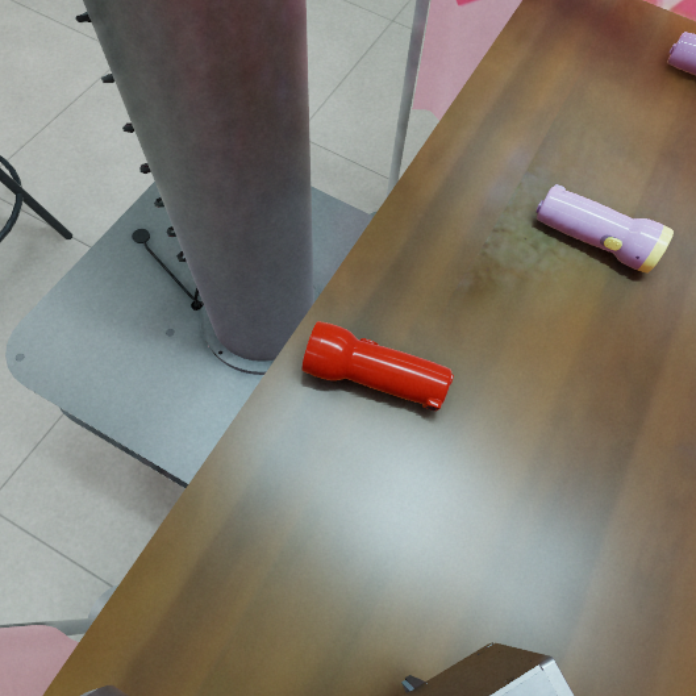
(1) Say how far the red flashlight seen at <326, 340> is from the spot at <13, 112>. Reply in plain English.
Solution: About 63.2 in apart.
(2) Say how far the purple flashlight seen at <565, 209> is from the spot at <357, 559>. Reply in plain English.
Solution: About 14.5 in apart.
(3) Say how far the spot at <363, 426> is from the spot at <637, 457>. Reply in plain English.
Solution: About 9.1 in apart.
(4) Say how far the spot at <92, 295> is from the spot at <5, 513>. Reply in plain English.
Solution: About 22.3 in apart.
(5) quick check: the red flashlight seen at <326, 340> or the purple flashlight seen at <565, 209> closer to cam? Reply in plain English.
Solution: The red flashlight is the nearer one.
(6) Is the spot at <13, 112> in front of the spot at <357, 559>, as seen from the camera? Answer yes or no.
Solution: No
